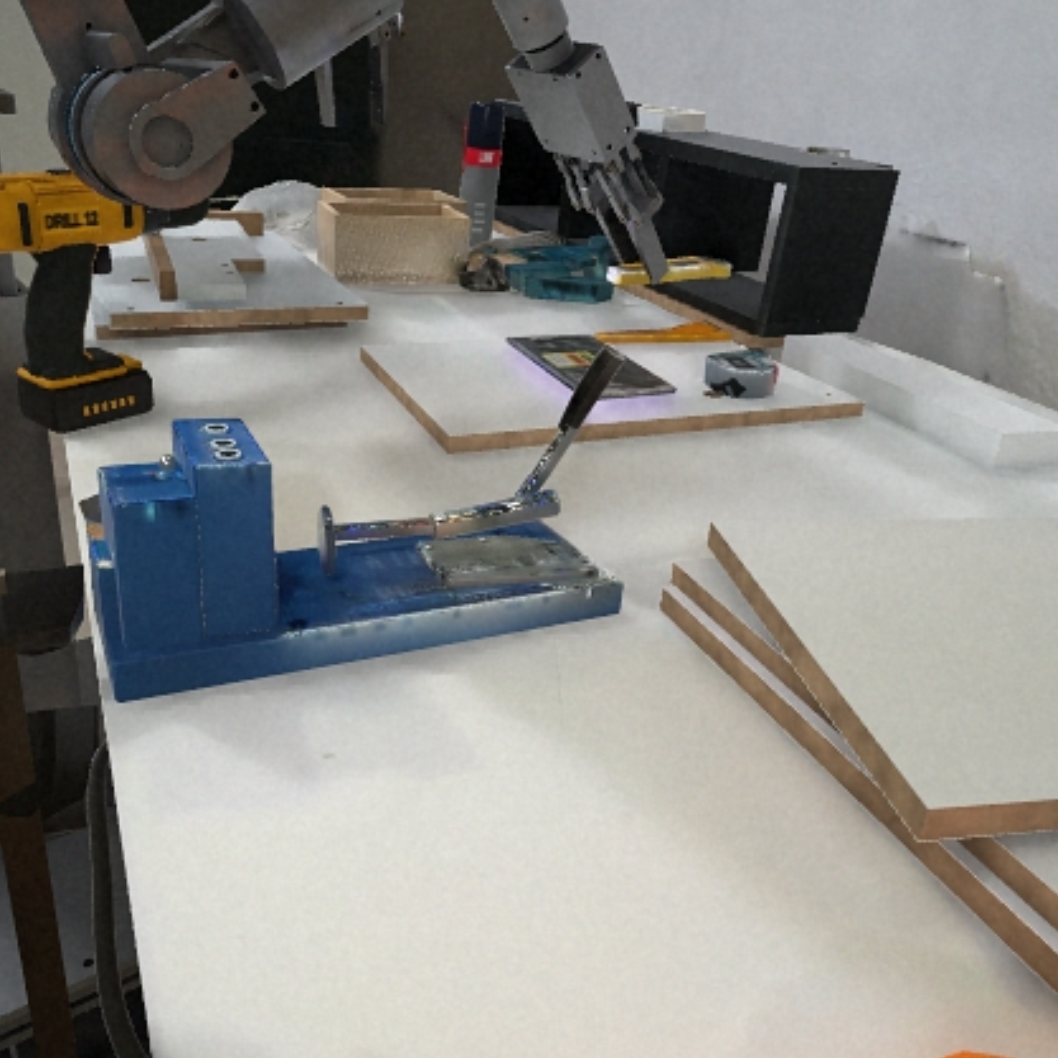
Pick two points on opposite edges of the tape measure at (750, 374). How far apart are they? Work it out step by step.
Physical size ≈ 6.3 cm
Endpoints: (705, 374), (778, 374)
Size in the image = 778 − 705 = 73 px
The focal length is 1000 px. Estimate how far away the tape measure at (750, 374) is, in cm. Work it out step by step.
Depth = focal length × physical size ÷ size in the image = 1000 × 6.3 ÷ 73 = 86.3 cm
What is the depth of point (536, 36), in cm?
75.1
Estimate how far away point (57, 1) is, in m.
0.498
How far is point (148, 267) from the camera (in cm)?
105.9
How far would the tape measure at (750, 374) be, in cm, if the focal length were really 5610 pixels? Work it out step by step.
Depth = focal length × physical size ÷ size in the image = 5610 × 6.3 ÷ 73 = 484.2 cm
